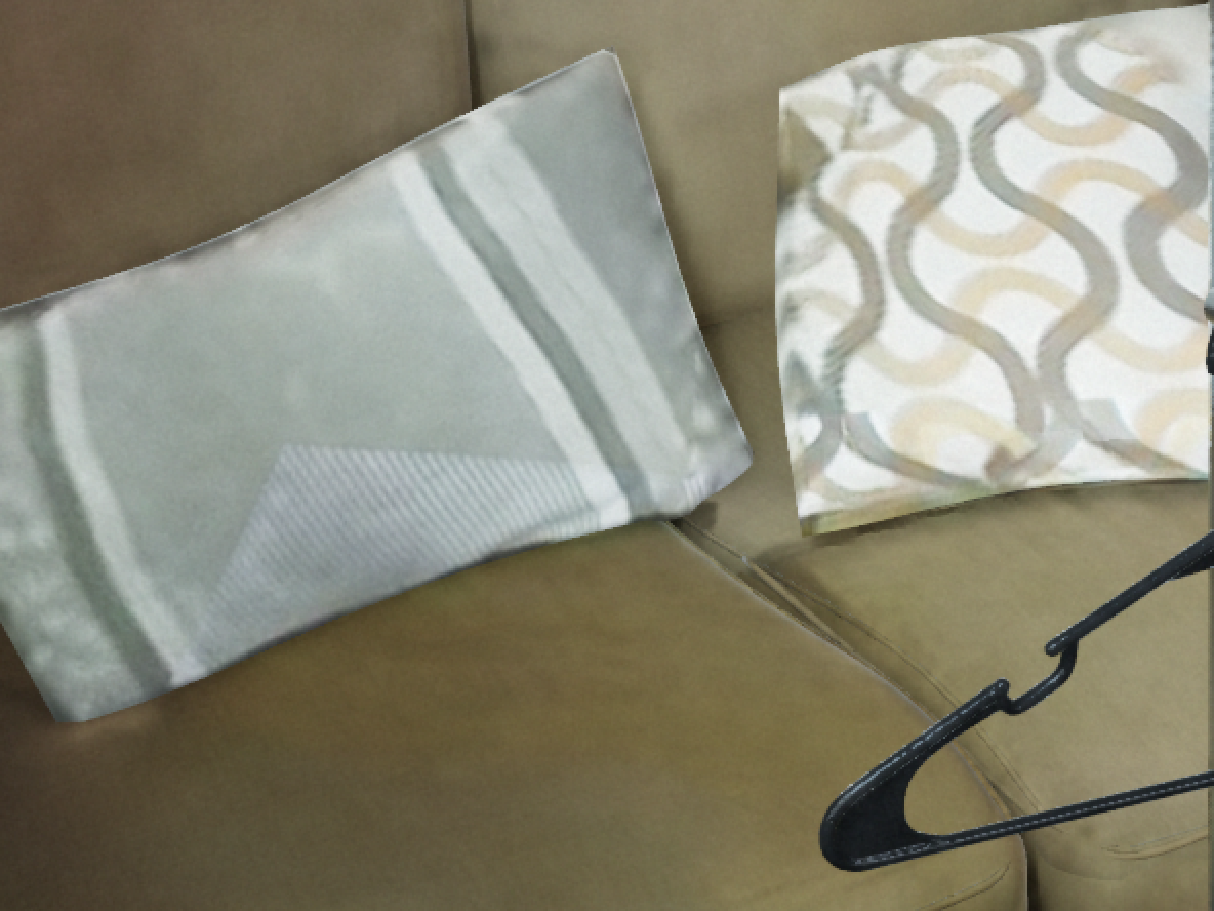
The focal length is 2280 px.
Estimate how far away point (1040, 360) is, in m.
1.599
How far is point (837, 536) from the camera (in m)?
1.592
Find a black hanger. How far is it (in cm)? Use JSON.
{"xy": [856, 832], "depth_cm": 96.5}
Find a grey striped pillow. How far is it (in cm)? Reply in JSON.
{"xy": [446, 300], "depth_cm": 167.1}
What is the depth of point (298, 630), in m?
1.572
